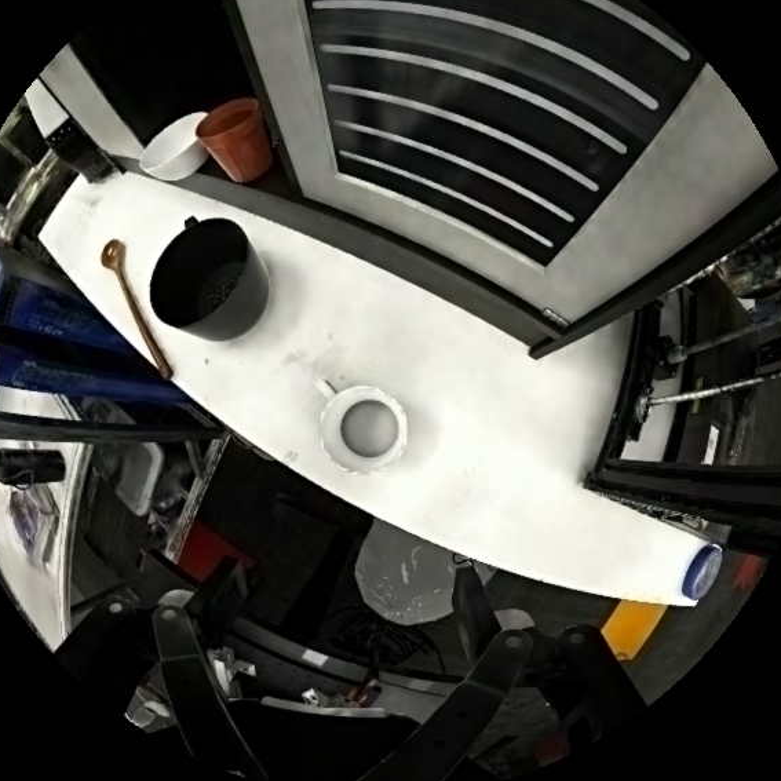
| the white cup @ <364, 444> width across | 3 inches |
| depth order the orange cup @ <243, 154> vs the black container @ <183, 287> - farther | The black container |
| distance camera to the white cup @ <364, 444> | 12 inches |
